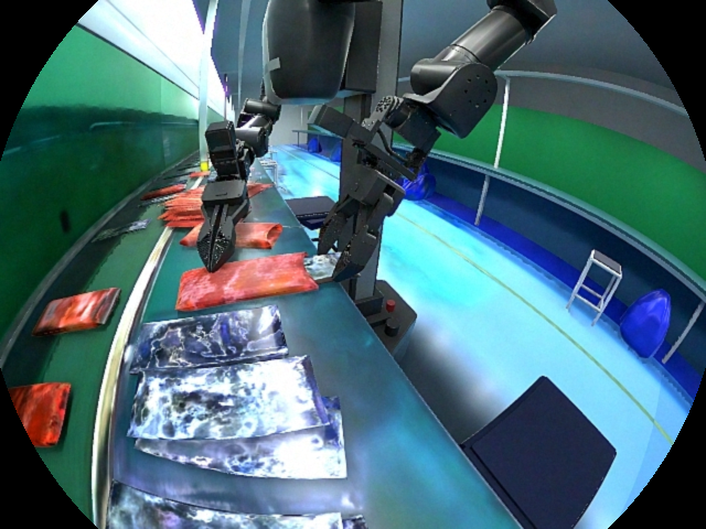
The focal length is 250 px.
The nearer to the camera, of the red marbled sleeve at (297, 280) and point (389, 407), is point (389, 407).
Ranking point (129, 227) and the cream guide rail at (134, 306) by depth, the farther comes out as point (129, 227).
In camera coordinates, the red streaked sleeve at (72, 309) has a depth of 0.22 metres.
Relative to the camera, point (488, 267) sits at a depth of 1.91 metres.
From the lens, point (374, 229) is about 0.33 metres away.
